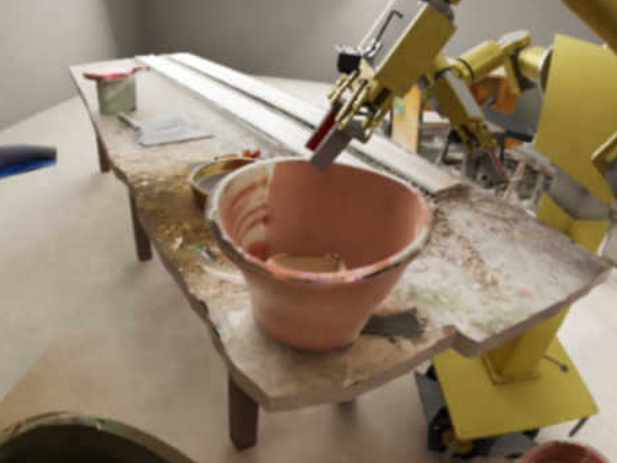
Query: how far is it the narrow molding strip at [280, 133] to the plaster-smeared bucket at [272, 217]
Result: 616 mm
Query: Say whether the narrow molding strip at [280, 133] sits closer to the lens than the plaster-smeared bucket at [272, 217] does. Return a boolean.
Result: False
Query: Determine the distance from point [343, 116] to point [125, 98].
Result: 1161 mm
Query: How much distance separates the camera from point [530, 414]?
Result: 1009 mm
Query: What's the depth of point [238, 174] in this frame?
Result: 559 mm
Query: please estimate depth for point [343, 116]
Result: 434 mm
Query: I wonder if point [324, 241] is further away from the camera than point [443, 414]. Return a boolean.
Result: False
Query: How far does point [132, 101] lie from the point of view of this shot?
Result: 1360 mm
